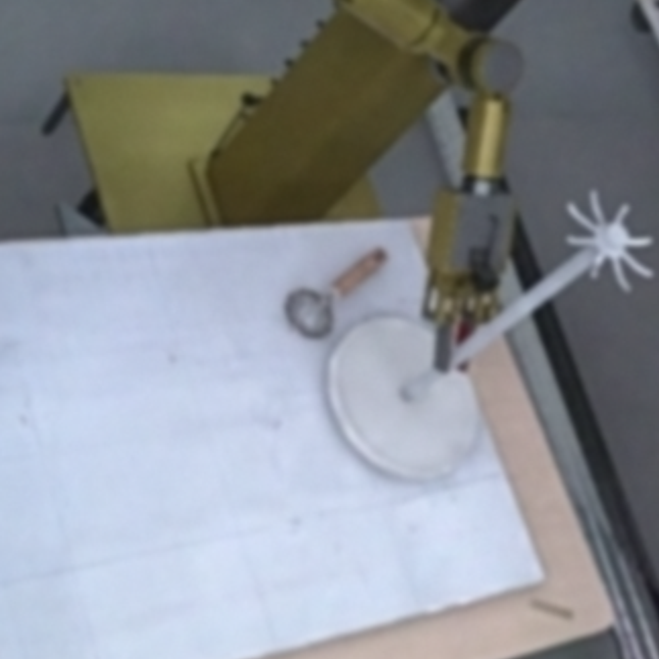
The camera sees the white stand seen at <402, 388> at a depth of 1.88 metres.
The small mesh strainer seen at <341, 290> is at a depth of 1.91 metres.
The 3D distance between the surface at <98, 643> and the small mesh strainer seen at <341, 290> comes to 0.55 metres.
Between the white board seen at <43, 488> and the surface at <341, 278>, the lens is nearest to the white board seen at <43, 488>.
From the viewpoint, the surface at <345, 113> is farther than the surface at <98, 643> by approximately 0.49 metres.
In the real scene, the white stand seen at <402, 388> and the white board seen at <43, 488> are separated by 0.48 metres, point to point.
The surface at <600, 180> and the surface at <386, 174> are 0.57 metres apart.
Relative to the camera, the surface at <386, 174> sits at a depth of 2.97 metres.
